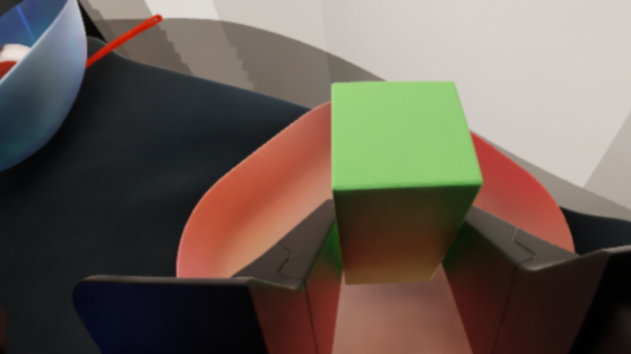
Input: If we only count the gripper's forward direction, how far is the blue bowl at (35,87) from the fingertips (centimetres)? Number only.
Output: 5.4
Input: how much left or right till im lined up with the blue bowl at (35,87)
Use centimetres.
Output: 17.7 left
